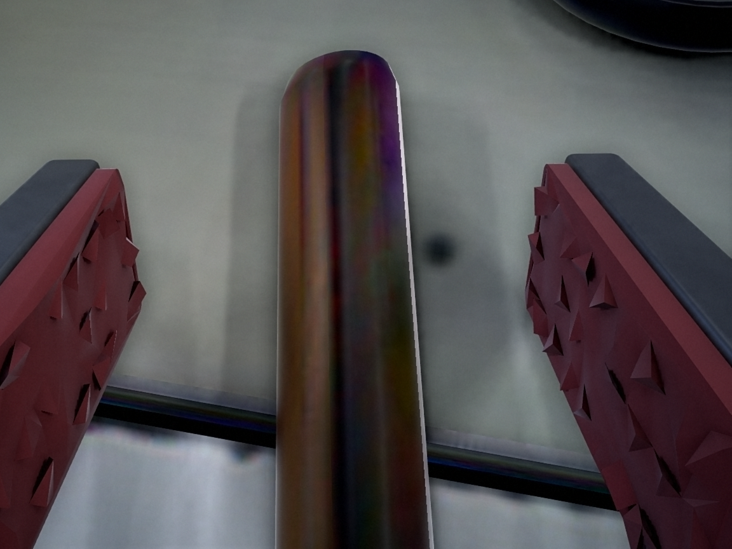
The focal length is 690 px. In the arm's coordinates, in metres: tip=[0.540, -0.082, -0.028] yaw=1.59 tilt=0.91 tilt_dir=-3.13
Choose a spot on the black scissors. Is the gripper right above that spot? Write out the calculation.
Black scissors: pixel (635, 24)
Where the gripper would land: (332, 277)
Error right in the image ≈ 0.040 m
Error up in the image ≈ 0.033 m
Image right, in the arm's axes = (cos(yaw), sin(yaw)) = (cos(1.59), sin(1.59)) = (-0.019, 1.000)
Image up, in the arm's axes = (-sin(yaw), cos(yaw)) = (-1.000, -0.019)
Move = error right * image right + error up * image up = 0.040 * (-0.019, 1.000) + 0.033 * (-1.000, -0.019) = (-0.034, 0.039) m
Goal = tip + move = (0.540, -0.082) + (-0.034, 0.039) = (0.506, -0.043) m
Distance to move = sqrt((-0.034)^2 + 0.039^2) = 0.052 m
Lined up (within 0.02 m)? 0.052 >= 0.02, so no
